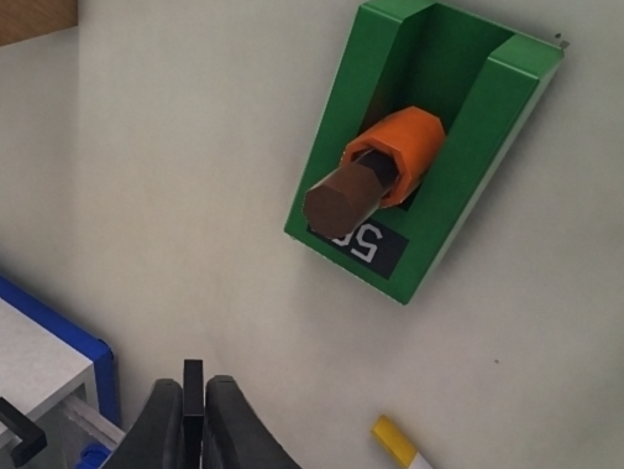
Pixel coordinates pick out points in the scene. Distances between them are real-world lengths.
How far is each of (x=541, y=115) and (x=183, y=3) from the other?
0.149 meters

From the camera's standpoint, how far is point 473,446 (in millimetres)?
280

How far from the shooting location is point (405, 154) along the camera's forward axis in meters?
0.185

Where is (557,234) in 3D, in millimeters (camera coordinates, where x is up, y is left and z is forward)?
(0, -81, 219)

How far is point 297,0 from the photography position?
0.225 metres

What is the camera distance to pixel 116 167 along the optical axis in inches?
12.61

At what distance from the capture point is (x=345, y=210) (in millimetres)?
165

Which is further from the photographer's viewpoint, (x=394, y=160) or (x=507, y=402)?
(x=507, y=402)

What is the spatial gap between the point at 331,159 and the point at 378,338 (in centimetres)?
10.5

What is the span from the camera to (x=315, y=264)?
0.913ft

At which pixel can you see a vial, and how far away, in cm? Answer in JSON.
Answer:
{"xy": [363, 194], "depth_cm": 16.9}

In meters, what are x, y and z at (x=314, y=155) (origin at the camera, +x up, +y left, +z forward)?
(0.028, 0.000, 0.212)

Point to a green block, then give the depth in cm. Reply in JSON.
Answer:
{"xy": [442, 63], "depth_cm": 20.5}

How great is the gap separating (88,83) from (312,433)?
0.233m

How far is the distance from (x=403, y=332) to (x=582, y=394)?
6.9cm

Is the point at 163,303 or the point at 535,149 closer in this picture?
the point at 535,149

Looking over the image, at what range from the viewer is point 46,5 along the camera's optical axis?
262 mm

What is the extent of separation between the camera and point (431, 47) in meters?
0.205
